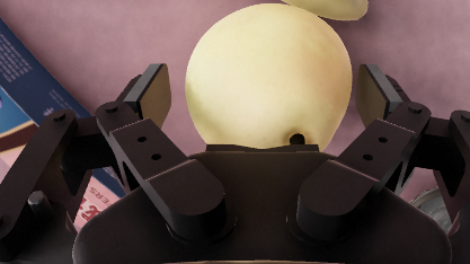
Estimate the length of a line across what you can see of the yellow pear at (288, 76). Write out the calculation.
Physical size: about 6.8 cm
Edge pixels: (186, 73), (351, 79)
Size in pixels = sqrt((351 - 186)^2 + (79 - 73)^2) = 165 px
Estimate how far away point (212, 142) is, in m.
0.139
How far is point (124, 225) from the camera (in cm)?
6.4
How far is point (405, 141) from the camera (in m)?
0.082
